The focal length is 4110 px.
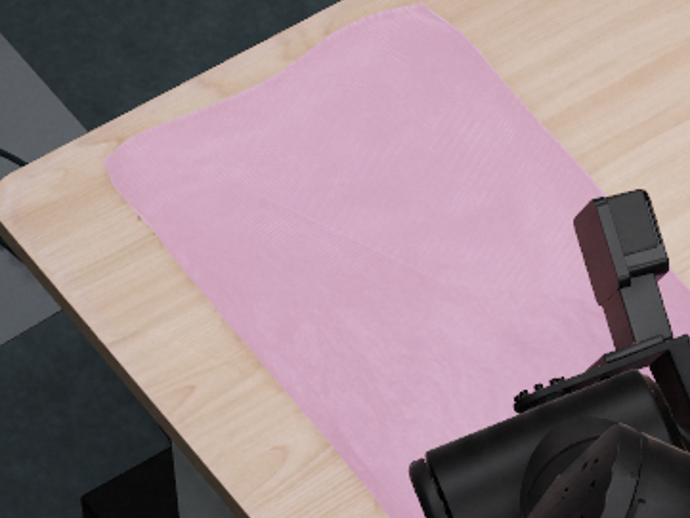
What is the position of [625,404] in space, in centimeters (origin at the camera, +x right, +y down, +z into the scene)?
(12.8, 6.6, 186.8)

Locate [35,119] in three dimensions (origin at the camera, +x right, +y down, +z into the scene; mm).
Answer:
(-238, -107, 3159)

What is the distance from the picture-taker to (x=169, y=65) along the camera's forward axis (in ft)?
10.472

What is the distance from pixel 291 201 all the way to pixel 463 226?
0.097 metres

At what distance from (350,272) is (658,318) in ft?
0.962

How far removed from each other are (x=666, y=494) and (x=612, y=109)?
28.87 inches

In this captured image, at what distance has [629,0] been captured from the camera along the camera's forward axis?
2369mm

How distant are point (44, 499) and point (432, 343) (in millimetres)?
776

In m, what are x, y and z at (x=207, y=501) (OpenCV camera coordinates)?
(-0.076, 0.133, 2.256)

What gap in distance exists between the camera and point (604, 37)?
235.2cm

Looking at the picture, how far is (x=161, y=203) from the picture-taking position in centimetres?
227.9

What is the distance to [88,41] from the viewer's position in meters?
3.211

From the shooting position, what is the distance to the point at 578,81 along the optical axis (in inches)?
91.76

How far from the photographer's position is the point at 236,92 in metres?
2.332

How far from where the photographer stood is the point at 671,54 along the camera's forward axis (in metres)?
2.342

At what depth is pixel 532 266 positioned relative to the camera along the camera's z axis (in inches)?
88.27
